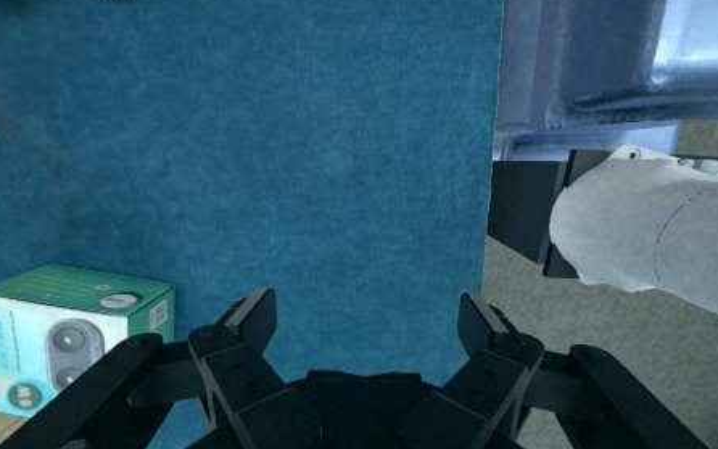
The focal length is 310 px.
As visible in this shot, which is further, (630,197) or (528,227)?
(528,227)

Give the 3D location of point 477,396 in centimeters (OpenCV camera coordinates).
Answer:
(2.6, 3.9, 6.4)

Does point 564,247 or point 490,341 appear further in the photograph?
point 564,247

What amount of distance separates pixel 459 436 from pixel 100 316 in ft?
1.412

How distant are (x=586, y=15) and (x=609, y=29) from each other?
0.202ft

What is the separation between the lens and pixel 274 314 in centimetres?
14.2

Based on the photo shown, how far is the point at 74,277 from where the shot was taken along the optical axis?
1.350ft

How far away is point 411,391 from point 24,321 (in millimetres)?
474

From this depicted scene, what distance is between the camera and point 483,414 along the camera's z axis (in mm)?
59

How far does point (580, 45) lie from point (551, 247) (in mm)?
299

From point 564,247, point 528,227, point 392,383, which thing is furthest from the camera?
point 528,227

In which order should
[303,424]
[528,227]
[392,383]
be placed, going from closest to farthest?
1. [303,424]
2. [392,383]
3. [528,227]

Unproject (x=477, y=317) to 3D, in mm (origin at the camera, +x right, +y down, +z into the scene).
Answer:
(46, 38, 116)

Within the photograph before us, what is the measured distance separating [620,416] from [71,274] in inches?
21.99

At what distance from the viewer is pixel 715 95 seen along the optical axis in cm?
38.8

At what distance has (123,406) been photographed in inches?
2.97

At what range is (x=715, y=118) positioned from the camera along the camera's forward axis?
459mm

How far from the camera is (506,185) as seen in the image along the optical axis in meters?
0.553

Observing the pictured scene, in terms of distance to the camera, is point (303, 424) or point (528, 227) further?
point (528, 227)

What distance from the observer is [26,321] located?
1.145 ft

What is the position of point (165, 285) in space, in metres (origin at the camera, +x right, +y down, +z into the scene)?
(-0.263, 0.090, 0.433)

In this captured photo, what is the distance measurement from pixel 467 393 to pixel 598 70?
0.538 metres

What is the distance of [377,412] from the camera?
0.067 meters
